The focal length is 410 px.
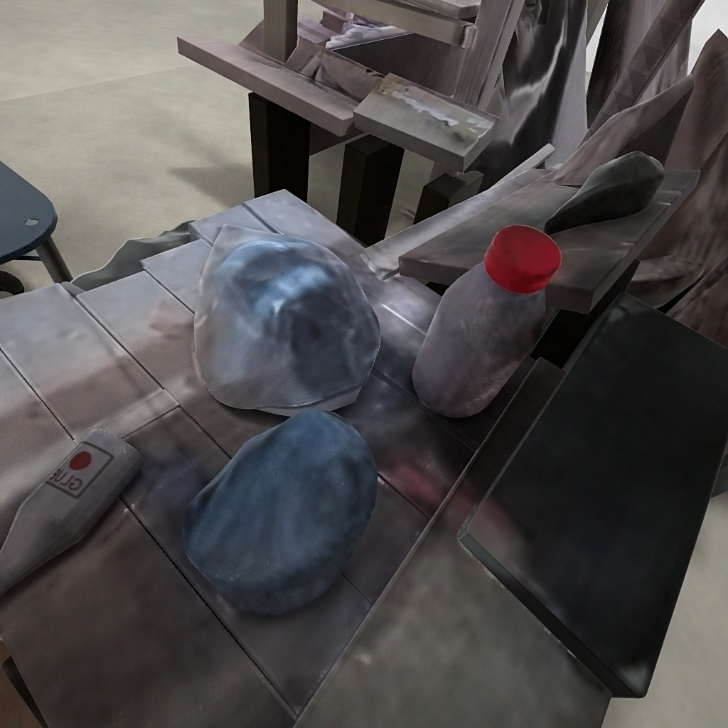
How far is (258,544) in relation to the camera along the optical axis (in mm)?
143

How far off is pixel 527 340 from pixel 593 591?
120 millimetres

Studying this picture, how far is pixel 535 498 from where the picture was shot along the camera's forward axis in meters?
0.212

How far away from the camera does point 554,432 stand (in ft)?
0.791

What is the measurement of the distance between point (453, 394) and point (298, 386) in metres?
0.088

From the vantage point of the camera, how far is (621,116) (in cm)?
37.6

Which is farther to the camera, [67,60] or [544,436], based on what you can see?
[67,60]

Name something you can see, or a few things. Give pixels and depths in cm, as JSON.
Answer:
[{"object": "small glue bottle", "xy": [91, 468], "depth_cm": 18.1}, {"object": "plastic bag", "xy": [277, 326], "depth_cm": 23.8}]

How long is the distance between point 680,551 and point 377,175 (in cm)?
69.1

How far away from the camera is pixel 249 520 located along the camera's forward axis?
5.71 inches

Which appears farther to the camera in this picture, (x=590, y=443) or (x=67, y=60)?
(x=67, y=60)

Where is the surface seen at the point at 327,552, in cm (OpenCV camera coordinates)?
(-1.3, 6.7, 14.5)

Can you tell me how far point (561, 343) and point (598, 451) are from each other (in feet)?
0.495

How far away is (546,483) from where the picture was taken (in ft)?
0.718

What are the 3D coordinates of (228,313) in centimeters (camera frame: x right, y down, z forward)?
(-8.8, -3.2, 26.3)

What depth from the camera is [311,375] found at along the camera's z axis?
0.730 feet

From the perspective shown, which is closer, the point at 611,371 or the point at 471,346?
the point at 471,346

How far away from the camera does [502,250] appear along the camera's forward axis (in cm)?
17.7
